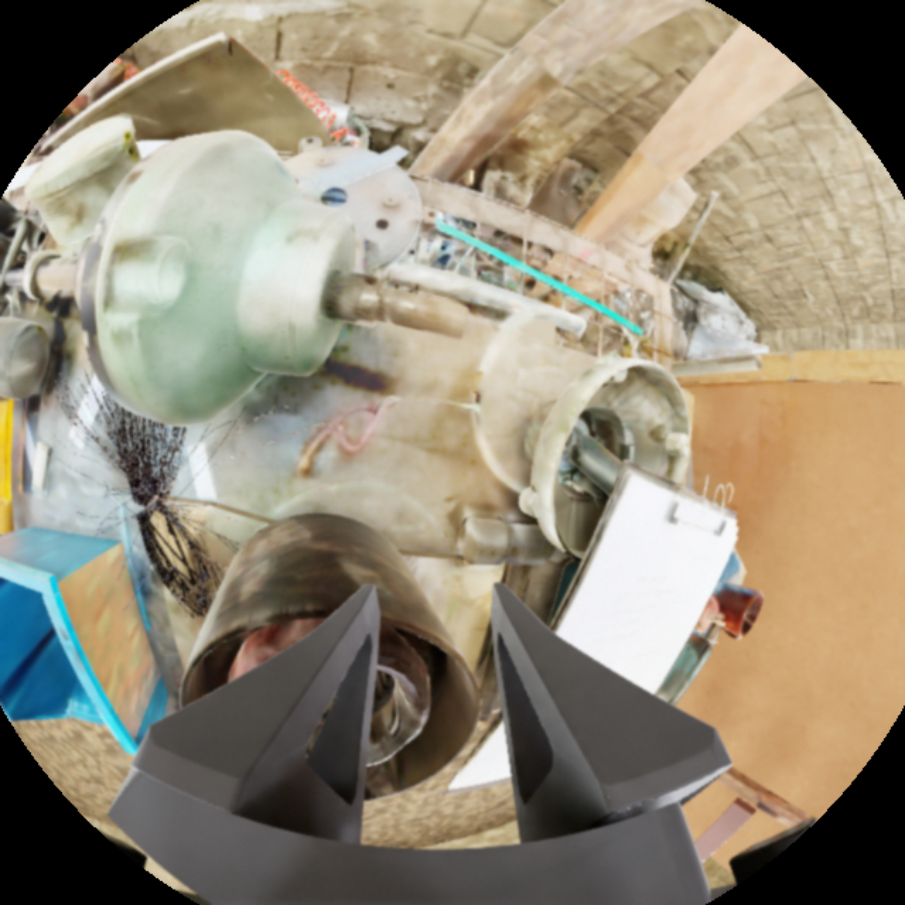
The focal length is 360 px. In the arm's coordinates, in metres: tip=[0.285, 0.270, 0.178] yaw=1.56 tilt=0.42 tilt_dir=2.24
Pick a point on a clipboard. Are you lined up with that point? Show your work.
Clipboard: pixel (622, 621)
Spot straight below the gripper: (362, 488)
Offset right in the image ≈ 0.170 m
Offset up in the image ≈ -0.101 m
Image right, in the arm's axes = (cos(yaw), sin(yaw)) = (cos(1.56), sin(1.56)) = (0.011, 1.000)
Image up, in the arm's axes = (-sin(yaw), cos(yaw)) = (-1.000, 0.011)
Move = offset right · image right + offset up · image up = 0.170 · (0.011, 1.000) + (-0.101) · (-1.000, 0.011) = (0.103, 0.169) m
New position = tip + move = (0.285, 0.270) + (0.103, 0.169) = (0.388, 0.439) m
Length of the move = √(0.103² + 0.169²) = 0.198 m
Lined up (within 0.02 m)? 0.198 ≥ 0.02, so no
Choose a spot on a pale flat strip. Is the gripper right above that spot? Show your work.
Pale flat strip: pixel (341, 178)
Spot straight below the gripper: (362, 488)
Offset right in the image ≈ -0.023 m
Offset up in the image ≈ 0.257 m
Image right, in the arm's axes = (cos(yaw), sin(yaw)) = (cos(1.56), sin(1.56)) = (0.011, 1.000)
Image up, in the arm's axes = (-sin(yaw), cos(yaw)) = (-1.000, 0.011)
Move = offset right · image right + offset up · image up = -0.023 · (0.011, 1.000) + 0.257 · (-1.000, 0.011) = (-0.257, -0.020) m
New position = tip + move = (0.285, 0.270) + (-0.257, -0.020) = (0.028, 0.250) m
Length of the move = √((-0.257)² + (-0.020)²) = 0.258 m
Lined up (within 0.02 m)? 0.258 ≥ 0.02, so no
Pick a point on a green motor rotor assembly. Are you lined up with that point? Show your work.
Green motor rotor assembly: pixel (197, 219)
Spot straight below the gripper: (362, 488)
Offset right in the image ≈ -0.080 m
Offset up in the image ≈ 0.131 m
Image right, in the arm's axes = (cos(yaw), sin(yaw)) = (cos(1.56), sin(1.56)) = (0.011, 1.000)
Image up, in the arm's axes = (-sin(yaw), cos(yaw)) = (-1.000, 0.011)
Move = offset right · image right + offset up · image up = -0.080 · (0.011, 1.000) + 0.131 · (-1.000, 0.011) = (-0.132, -0.079) m
New position = tip + move = (0.285, 0.270) + (-0.132, -0.079) = (0.153, 0.191) m
Length of the move = √((-0.132)² + (-0.079)²) = 0.154 m
Lined up (within 0.02 m)? 0.154 ≥ 0.02, so no
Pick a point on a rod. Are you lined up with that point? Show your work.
Rod: pixel (526, 307)
Spot straight below the gripper: (362, 488)
Offset right in the image ≈ 0.157 m
Offset up in the image ≈ 0.157 m
Image right, in the arm's axes = (cos(yaw), sin(yaw)) = (cos(1.56), sin(1.56)) = (0.011, 1.000)
Image up, in the arm's axes = (-sin(yaw), cos(yaw)) = (-1.000, 0.011)
Move = offset right · image right + offset up · image up = 0.157 · (0.011, 1.000) + 0.157 · (-1.000, 0.011) = (-0.155, 0.159) m
New position = tip + move = (0.285, 0.270) + (-0.155, 0.159) = (0.130, 0.429) m
Length of the move = √((-0.155)² + 0.159²) = 0.222 m
Lined up (within 0.02 m)? 0.222 ≥ 0.02, so no
